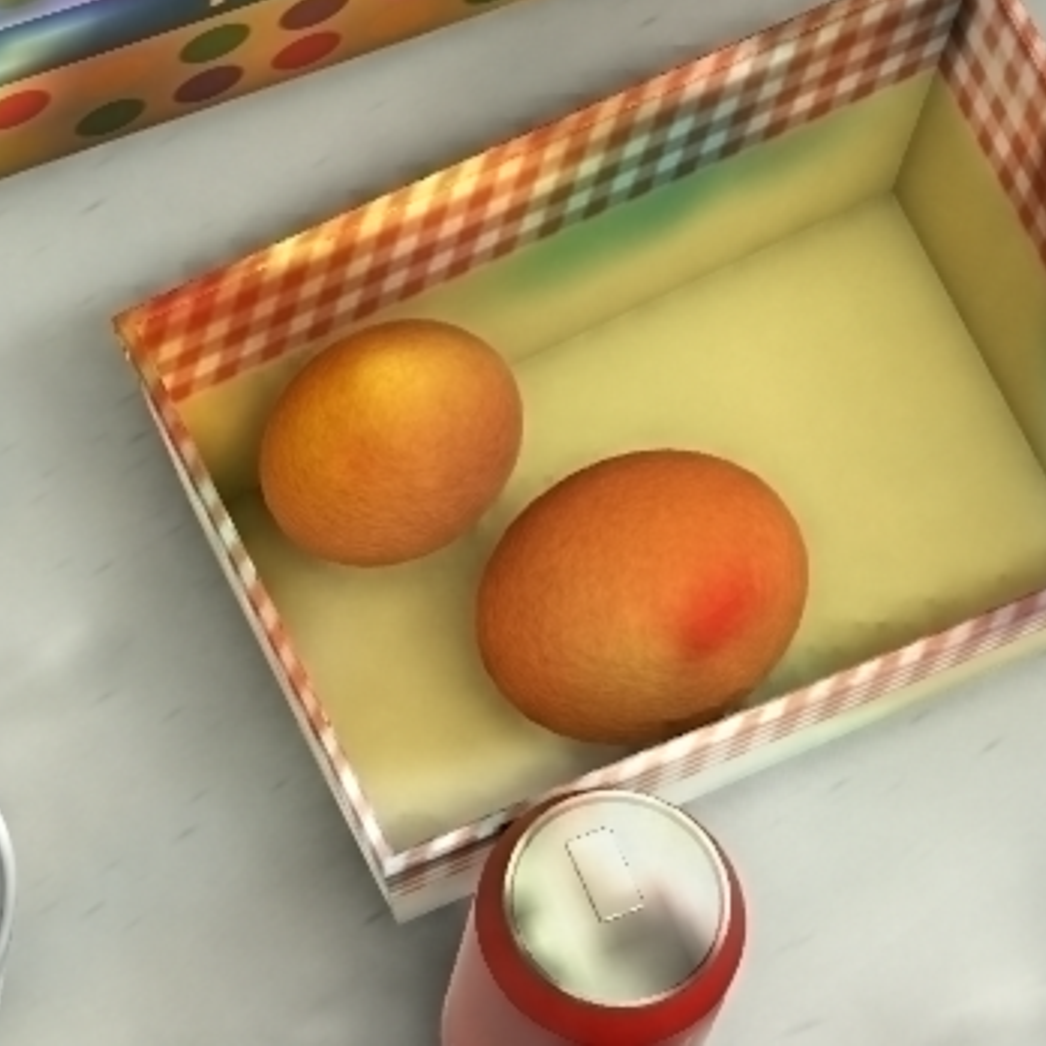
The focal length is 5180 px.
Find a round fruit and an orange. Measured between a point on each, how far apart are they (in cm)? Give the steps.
Round fruit: at (449, 425), depth ~ 132.5 cm
Orange: at (641, 620), depth ~ 131.0 cm
Offset in the image plane ~ 6.9 cm
Depth offset = 132.5 - 131.0 = 1.5 cm
Total distance = sqrt(offset in the image plane**2 + depth offset**2) = sqrt(6.9**2 + 1.5**2) = 7.1 cm
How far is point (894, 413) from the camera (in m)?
1.430
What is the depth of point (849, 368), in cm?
143.5
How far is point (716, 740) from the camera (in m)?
1.287
